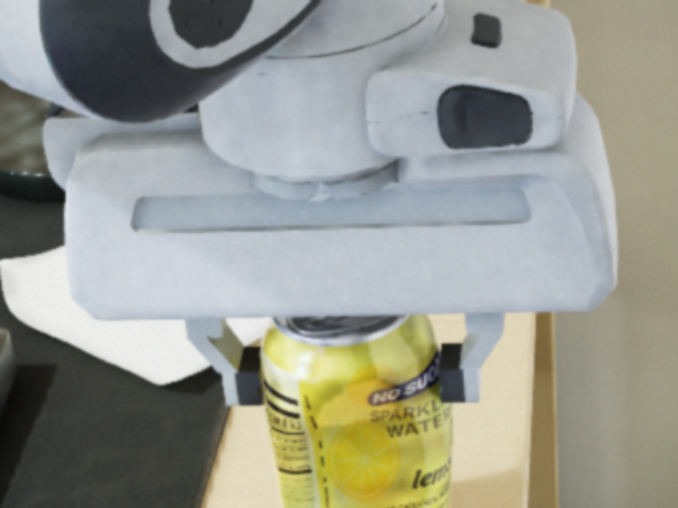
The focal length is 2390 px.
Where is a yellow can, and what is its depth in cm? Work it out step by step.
Pixel: (341, 419)
Edge pixels: (272, 454), (452, 451)
Span in pixels = sqrt((452 - 272)^2 + (454 - 451)^2) = 180 px
Real span ≈ 7.1 cm
Depth = focal length * real span / span in pixels = 2390 * 7.1 / 180 = 94.3 cm
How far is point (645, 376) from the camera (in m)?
1.834
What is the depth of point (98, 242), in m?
0.873
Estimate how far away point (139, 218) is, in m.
0.867
